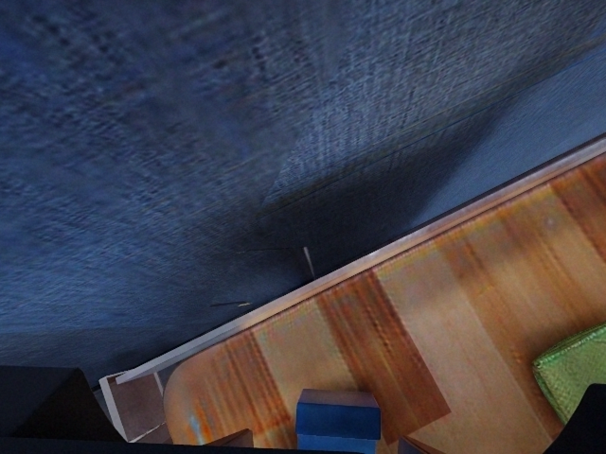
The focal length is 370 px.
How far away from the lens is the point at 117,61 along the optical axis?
89 millimetres

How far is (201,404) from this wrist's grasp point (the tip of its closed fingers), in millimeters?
56

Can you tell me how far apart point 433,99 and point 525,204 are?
0.230 feet

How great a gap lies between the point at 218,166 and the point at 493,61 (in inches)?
5.77

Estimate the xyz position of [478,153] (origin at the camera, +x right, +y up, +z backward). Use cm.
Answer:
(17.2, 7.2, -36.4)

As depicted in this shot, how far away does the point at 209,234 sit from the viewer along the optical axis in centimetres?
22.4

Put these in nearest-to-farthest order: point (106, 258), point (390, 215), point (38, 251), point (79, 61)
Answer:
point (79, 61) → point (38, 251) → point (106, 258) → point (390, 215)

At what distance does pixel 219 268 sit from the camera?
0.307 m

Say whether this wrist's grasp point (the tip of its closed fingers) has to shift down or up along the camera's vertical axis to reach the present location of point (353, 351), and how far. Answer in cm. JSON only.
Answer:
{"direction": "up", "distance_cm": 2.8}

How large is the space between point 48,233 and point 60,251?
2.0 centimetres

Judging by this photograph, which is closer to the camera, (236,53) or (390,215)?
(236,53)

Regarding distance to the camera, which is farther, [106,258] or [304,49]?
[106,258]

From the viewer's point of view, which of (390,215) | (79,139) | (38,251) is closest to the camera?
(79,139)

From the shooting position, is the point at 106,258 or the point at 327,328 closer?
the point at 327,328

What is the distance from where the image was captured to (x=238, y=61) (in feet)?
0.350

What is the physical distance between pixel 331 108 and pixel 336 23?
1.79 inches

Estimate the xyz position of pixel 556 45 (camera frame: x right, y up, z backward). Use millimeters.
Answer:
(140, 100, -205)

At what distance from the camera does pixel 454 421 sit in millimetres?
153

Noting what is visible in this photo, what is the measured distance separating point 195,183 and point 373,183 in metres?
0.165

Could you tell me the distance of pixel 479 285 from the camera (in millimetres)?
165

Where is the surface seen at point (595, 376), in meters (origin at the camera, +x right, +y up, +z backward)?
(0.115, -0.059, -0.146)

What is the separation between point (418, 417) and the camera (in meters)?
0.154

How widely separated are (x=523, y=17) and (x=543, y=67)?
87 millimetres

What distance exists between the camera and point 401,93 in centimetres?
17.2

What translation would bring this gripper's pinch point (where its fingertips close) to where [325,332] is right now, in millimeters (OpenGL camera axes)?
(2, 36, -22)

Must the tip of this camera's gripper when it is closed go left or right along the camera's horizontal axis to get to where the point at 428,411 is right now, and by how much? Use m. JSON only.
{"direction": "right", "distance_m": 0.044}

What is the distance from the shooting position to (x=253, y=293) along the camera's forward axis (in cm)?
51.9
